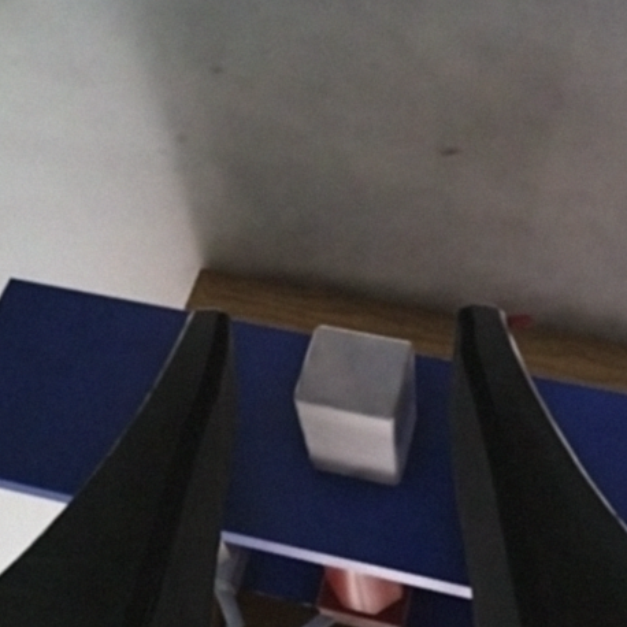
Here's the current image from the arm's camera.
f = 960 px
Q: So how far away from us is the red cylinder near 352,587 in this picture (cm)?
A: 22.3 cm.
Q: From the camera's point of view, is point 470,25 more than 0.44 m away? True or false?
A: False.
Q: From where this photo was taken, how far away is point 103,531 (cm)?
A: 10.8 cm.
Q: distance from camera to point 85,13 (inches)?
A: 9.1 in.
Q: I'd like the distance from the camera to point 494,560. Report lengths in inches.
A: 4.4 in.
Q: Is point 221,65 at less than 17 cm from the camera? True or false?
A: False.
